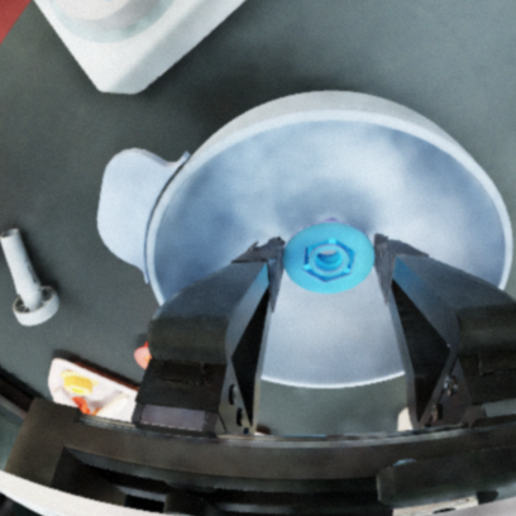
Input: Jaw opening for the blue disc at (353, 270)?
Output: 3.6 cm.
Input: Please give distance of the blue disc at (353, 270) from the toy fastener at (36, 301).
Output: 19.0 cm.
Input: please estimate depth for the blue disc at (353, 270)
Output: 14.6 cm.
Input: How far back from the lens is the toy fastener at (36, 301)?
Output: 17.5 cm.
